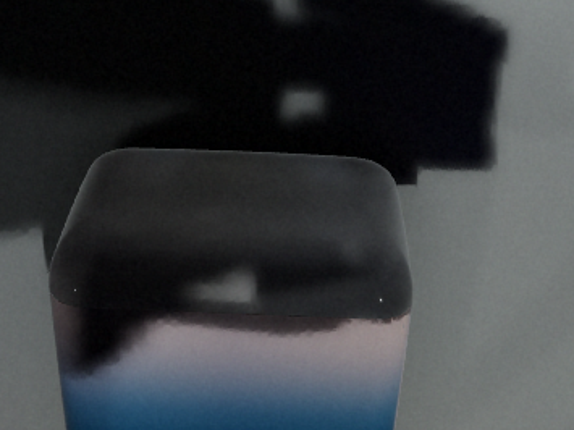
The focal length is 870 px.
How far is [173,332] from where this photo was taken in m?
0.14

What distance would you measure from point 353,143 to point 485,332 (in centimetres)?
5.5

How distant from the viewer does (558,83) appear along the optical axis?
155mm

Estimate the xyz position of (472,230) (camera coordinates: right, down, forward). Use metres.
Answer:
(0.037, 0.003, 0.173)

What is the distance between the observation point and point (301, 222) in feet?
0.45

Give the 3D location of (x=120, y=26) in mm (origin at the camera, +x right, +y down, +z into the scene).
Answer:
(-29, -33, 150)

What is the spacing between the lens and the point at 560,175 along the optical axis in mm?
165

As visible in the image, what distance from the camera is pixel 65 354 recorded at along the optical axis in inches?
5.57

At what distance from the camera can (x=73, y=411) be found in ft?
0.49

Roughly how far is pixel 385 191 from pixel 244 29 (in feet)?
0.12

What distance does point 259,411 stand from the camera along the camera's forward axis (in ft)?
0.48

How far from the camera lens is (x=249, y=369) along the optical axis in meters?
0.14

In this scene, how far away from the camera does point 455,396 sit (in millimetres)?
197

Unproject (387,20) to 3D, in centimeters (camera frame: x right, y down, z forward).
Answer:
(1.7, -3.4, 14.9)
